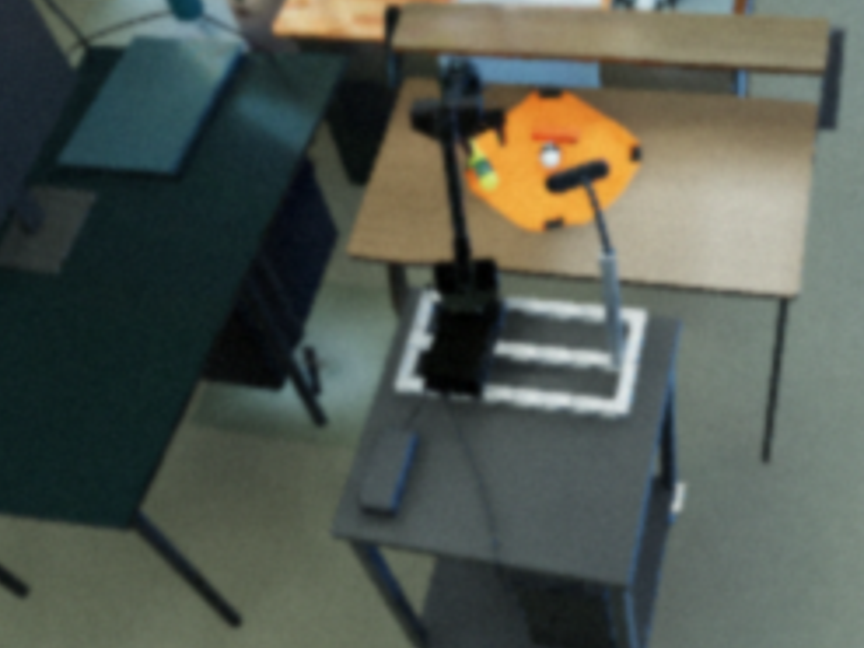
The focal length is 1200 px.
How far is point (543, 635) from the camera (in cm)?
226.5
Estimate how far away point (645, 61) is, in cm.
213.2
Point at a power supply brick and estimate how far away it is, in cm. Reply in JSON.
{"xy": [376, 495], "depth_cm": 184.3}
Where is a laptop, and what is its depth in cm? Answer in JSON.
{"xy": [166, 117], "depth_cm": 246.3}
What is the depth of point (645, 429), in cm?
188.2
